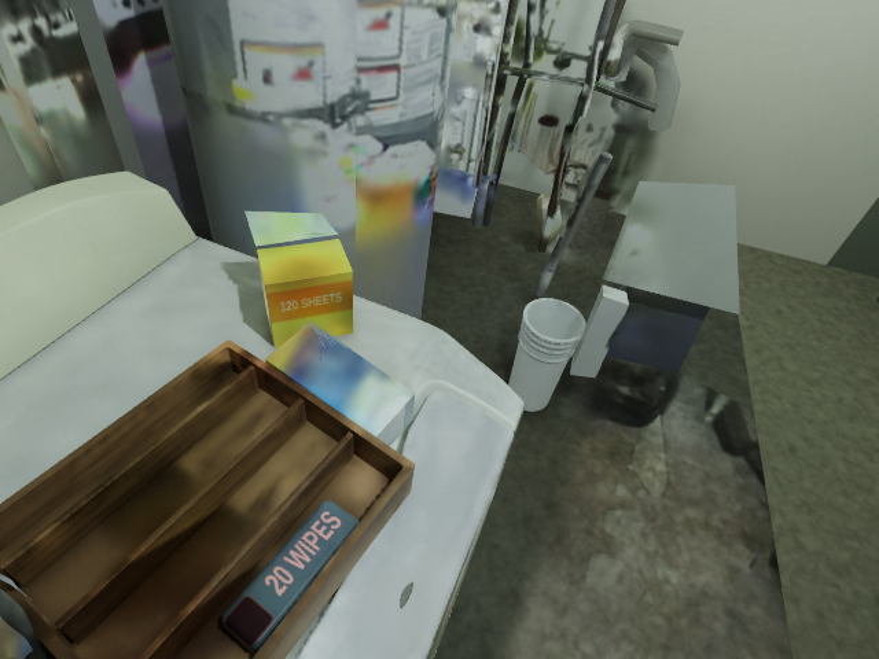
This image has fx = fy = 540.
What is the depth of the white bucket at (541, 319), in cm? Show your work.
Actual span: about 16.1 cm
Opposite edges: (518, 346), (566, 363)
Span in pixels = sqrt((566 - 518)^2 + (363 - 346)^2) = 51 px
Depth = focal length * actual span / span in pixels = 540 * 16.1 / 51 = 170.5 cm
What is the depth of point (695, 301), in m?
1.444
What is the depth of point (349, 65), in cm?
94.1
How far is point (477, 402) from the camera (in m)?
0.730
